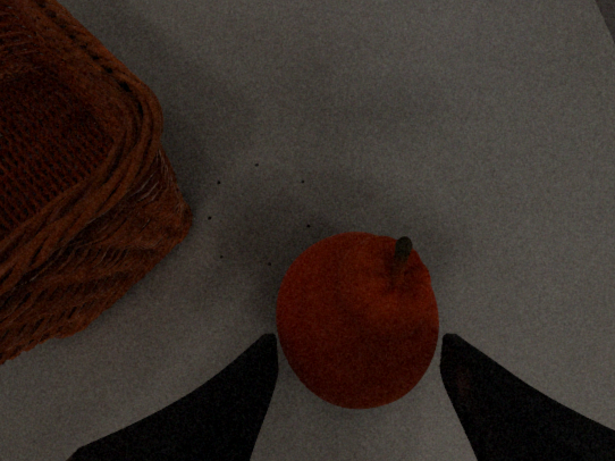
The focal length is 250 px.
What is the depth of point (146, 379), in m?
0.158
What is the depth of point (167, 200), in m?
0.136
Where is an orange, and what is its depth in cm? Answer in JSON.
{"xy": [368, 324], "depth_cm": 8.3}
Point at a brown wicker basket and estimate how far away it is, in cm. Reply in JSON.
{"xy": [55, 284], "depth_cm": 11.2}
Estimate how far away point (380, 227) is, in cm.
18.4
